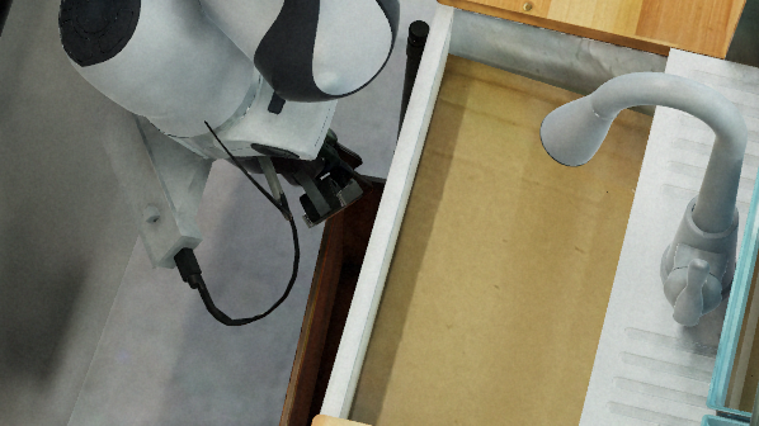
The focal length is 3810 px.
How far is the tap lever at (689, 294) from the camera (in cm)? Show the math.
Physical size ≈ 3.3 cm
Opposite edges: (670, 305), (717, 280)
Apparent size = √((717 − 670)² + (305 − 280)²) = 53 px
Distance = focal length × physical size / apparent size = 3810 × 3.3 / 53 = 237.2 cm
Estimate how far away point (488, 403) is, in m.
2.49
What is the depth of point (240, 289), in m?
3.07
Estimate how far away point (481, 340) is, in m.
2.51
